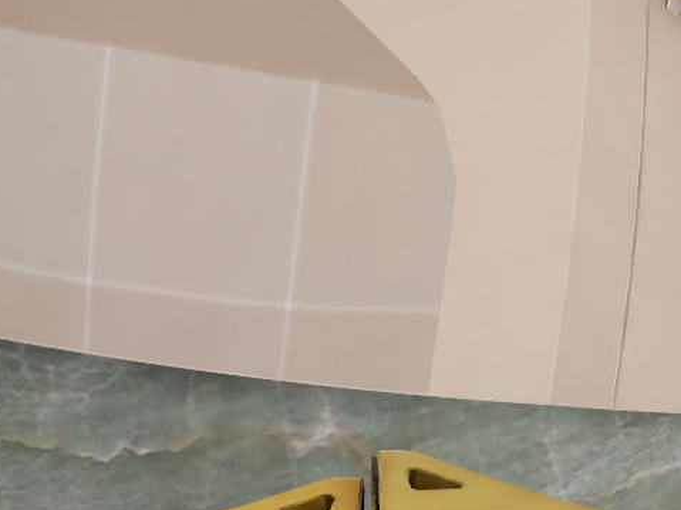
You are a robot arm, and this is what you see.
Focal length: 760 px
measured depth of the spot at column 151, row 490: 15.1 cm
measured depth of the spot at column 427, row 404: 16.8 cm
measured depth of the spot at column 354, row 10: 16.0 cm
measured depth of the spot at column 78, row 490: 14.7 cm
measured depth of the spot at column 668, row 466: 18.5 cm
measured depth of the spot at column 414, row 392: 16.3 cm
